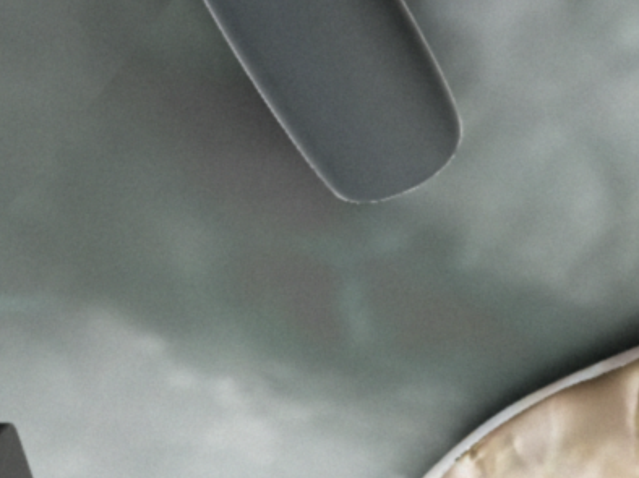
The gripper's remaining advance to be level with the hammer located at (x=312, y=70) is 10.5 centimetres.
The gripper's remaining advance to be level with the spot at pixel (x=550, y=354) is 14.6 centimetres.
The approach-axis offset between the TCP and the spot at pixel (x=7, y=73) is 13.1 centimetres.
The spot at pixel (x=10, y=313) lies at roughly 27.9 centimetres from the camera.
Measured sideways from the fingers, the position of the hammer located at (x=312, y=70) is 1.8 centimetres left.
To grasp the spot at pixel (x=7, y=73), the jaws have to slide left.
